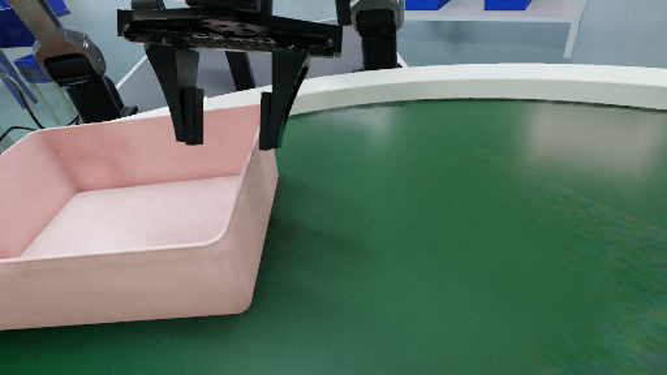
Of the spot at [246, 69] and the spot at [41, 240], the more distant from the viewpoint is the spot at [246, 69].
Of the spot at [349, 46] and the spot at [25, 259], the more distant from the viewpoint is the spot at [349, 46].
The scene depth at the spot at [18, 190] is 43.3 centimetres.
The distance of the spot at [246, 69] from the spot at [59, 231] is about 49.9 centimetres.
In the real scene, the spot at [41, 240] and the spot at [349, 46] are separated by 82.4 centimetres, point to point.
The range from the camera to the spot at [59, 231] is 45.1 centimetres.
The spot at [25, 236] has a depth from the camera of 43.3 centimetres.
